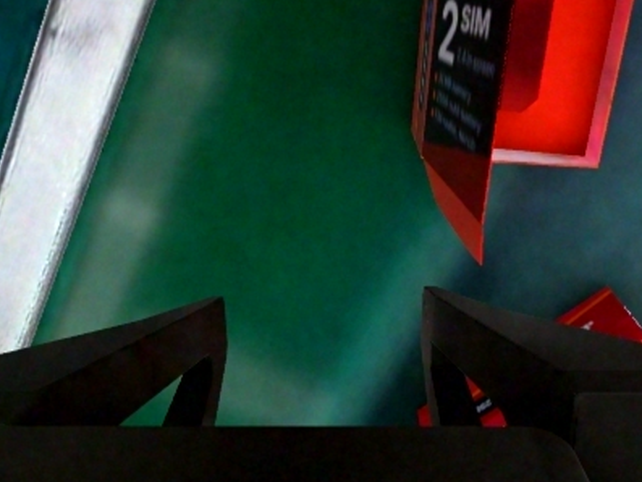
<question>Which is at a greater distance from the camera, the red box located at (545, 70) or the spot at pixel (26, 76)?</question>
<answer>the spot at pixel (26, 76)</answer>
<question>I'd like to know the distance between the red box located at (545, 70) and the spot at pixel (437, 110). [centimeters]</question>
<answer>6 centimeters</answer>
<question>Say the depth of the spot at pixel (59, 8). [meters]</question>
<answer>0.29 meters</answer>
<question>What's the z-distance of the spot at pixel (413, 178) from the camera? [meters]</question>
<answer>0.33 meters</answer>
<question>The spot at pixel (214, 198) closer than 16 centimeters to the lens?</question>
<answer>no</answer>
